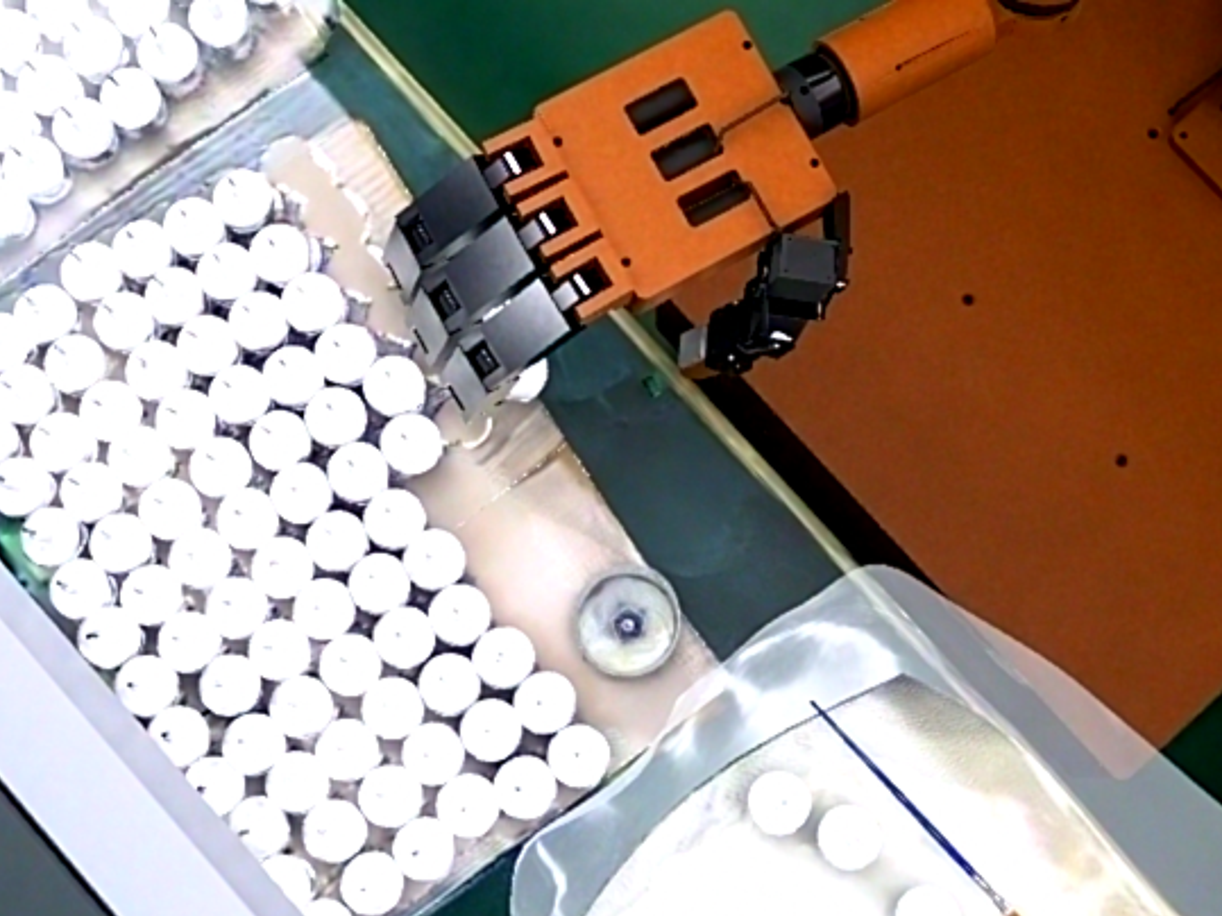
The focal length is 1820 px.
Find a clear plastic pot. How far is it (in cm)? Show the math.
Pixel: (638, 601)
Endpoints: (626, 565), (626, 675)
Size in the image = 675 - 565 = 110 px
Real size ≈ 6.5 cm
Distance from the camera = focal length · real size / size in the image = 1820 · 6.5 / 110 = 107.5 cm
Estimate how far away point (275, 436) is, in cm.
105.9
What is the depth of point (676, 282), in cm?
94.5
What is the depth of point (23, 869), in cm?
66.2
